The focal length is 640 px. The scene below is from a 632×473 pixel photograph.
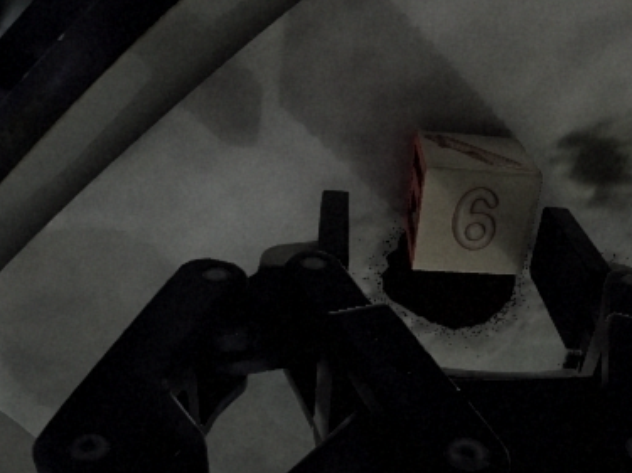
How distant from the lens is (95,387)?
0.088m

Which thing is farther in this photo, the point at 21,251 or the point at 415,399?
the point at 21,251

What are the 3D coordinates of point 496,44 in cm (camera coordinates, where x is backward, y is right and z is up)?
(-16.4, 4.9, 5.2)

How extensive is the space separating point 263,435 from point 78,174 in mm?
119

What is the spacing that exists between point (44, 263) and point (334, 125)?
0.106 m

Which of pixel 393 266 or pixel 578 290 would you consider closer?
pixel 578 290

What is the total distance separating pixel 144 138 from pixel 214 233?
37 mm

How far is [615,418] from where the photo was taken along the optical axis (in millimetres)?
81

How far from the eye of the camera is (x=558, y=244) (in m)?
0.152

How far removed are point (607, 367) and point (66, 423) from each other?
82mm

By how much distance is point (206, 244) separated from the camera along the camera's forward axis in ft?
0.647

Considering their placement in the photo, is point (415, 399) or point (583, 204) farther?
point (583, 204)

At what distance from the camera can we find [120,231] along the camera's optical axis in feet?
0.640

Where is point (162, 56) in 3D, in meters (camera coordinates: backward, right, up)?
(-0.172, -0.044, 0.051)

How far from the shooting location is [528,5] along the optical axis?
15.8 centimetres

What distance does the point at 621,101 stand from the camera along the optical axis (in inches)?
6.69

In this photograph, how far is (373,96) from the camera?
17.3 centimetres

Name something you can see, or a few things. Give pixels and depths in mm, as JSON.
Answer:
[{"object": "small cube block", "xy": [449, 228], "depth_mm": 158}]
